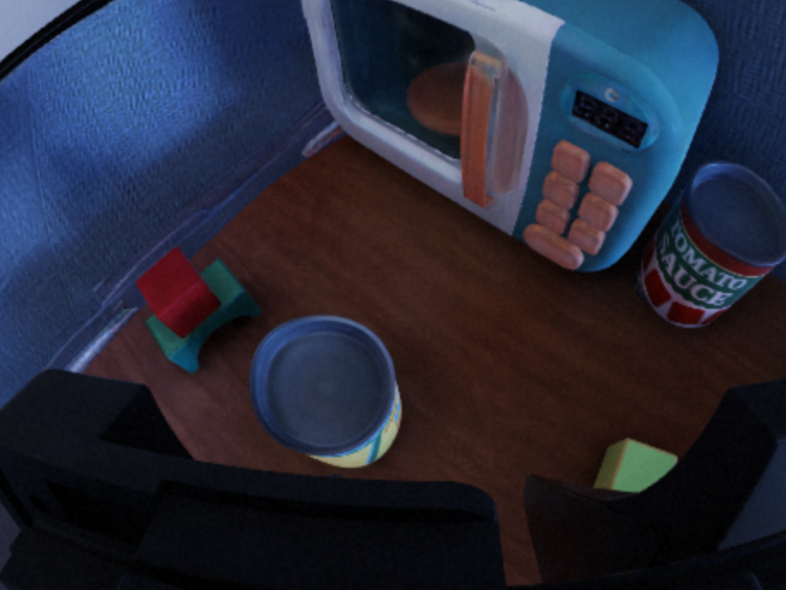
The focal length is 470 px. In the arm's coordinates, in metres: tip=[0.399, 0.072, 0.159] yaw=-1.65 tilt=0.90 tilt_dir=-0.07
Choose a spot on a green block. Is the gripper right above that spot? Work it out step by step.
Green block: pixel (228, 311)
Where the gripper would land: (434, 491)
Error right in the picture ≈ -0.114 m
Error up in the picture ≈ 0.087 m
Picture right, in the arm's axes = (cos(yaw), sin(yaw)) = (cos(-1.65), sin(-1.65)) = (-0.079, -0.997)
Picture up, in the arm's axes = (-sin(yaw), cos(yaw)) = (0.997, -0.079)
Move = error right × picture right + error up × picture up = -0.114 × (-0.079, -0.997) + 0.087 × (0.997, -0.079) = (0.096, 0.107) m
Goal = tip + move = (0.399, 0.072) + (0.096, 0.107) = (0.495, 0.179) m
Distance to move = √(0.096² + 0.107²) = 0.144 m
Lined up (within 0.02 m)? 0.144 ≥ 0.02, so no
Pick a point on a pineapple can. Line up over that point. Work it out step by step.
Pineapple can: pixel (319, 359)
Where the gripper would land: (434, 491)
Error right in the picture ≈ -0.053 m
Error up in the picture ≈ 0.057 m
Picture right, in the arm's axes = (cos(yaw), sin(yaw)) = (cos(-1.65), sin(-1.65)) = (-0.079, -0.997)
Picture up, in the arm's axes = (-sin(yaw), cos(yaw)) = (0.997, -0.079)
Move = error right × picture right + error up × picture up = -0.053 × (-0.079, -0.997) + 0.057 × (0.997, -0.079) = (0.061, 0.048) m
Goal = tip + move = (0.399, 0.072) + (0.061, 0.048) = (0.460, 0.120) m
Distance to move = √(0.061² + 0.048²) = 0.078 m
Already lined up (within 0.02 m)? 0.078 ≥ 0.02, so no
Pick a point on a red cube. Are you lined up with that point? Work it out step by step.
Red cube: pixel (178, 299)
Where the gripper would land: (434, 491)
Error right in the picture ≈ -0.127 m
Error up in the picture ≈ 0.078 m
Picture right, in the arm's axes = (cos(yaw), sin(yaw)) = (cos(-1.65), sin(-1.65)) = (-0.079, -0.997)
Picture up, in the arm's axes = (-sin(yaw), cos(yaw)) = (0.997, -0.079)
Move = error right × picture right + error up × picture up = -0.127 × (-0.079, -0.997) + 0.078 × (0.997, -0.079) = (0.088, 0.120) m
Goal = tip + move = (0.399, 0.072) + (0.088, 0.120) = (0.487, 0.192) m
Distance to move = √(0.088² + 0.120²) = 0.149 m
Lined up (within 0.02 m)? 0.149 ≥ 0.02, so no
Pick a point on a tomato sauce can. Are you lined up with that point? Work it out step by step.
Tomato sauce can: pixel (728, 230)
Where the gripper would land: (434, 491)
Error right in the picture ≈ 0.155 m
Error up in the picture ≈ 0.115 m
Picture right, in the arm's axes = (cos(yaw), sin(yaw)) = (cos(-1.65), sin(-1.65)) = (-0.079, -0.997)
Picture up, in the arm's axes = (-sin(yaw), cos(yaw)) = (0.997, -0.079)
Move = error right × picture right + error up × picture up = 0.155 × (-0.079, -0.997) + 0.115 × (0.997, -0.079) = (0.102, -0.164) m
Goal = tip + move = (0.399, 0.072) + (0.102, -0.164) = (0.501, -0.092) m
Distance to move = √(0.102² + (-0.164)²) = 0.193 m
Lined up (within 0.02 m)? 0.193 ≥ 0.02, so no
